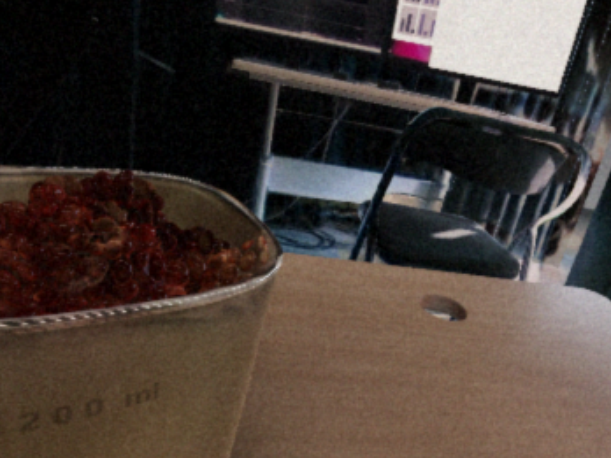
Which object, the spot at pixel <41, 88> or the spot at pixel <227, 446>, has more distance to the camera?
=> spot at pixel <227, 446>
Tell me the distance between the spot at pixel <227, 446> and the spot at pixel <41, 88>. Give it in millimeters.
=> 162
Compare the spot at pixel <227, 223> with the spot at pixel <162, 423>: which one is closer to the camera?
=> spot at pixel <162, 423>
